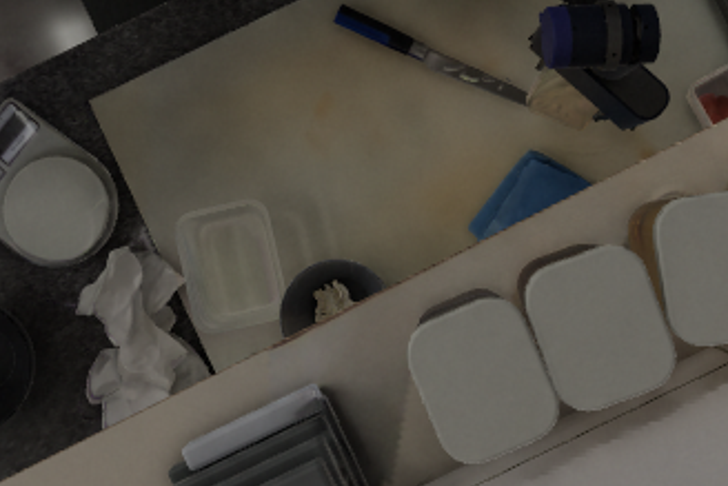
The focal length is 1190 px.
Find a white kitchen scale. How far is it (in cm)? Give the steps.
Position in the image: (25, 165)
Endpoints: (0, 241), (75, 144)
Size in pixels = √((75 - 0)² + (241 - 144)²) = 123 px
Actual size ≈ 15.9 cm
Depth = focal length · actual size / size in pixels = 1190 · 15.9 / 123 = 153.8 cm
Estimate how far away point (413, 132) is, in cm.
156.2
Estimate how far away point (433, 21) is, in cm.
156.8
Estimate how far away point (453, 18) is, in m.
1.568
